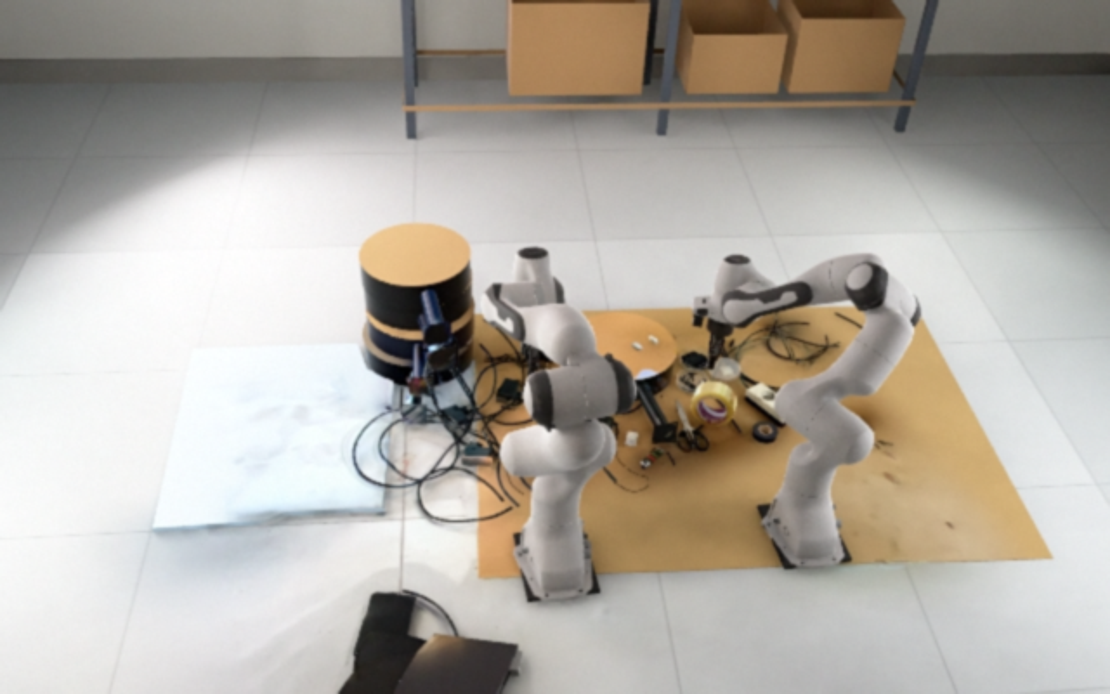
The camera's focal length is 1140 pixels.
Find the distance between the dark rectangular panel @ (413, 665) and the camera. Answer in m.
2.42 m

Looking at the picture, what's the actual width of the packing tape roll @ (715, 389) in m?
0.12 m

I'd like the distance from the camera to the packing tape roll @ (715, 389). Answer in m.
3.03 m

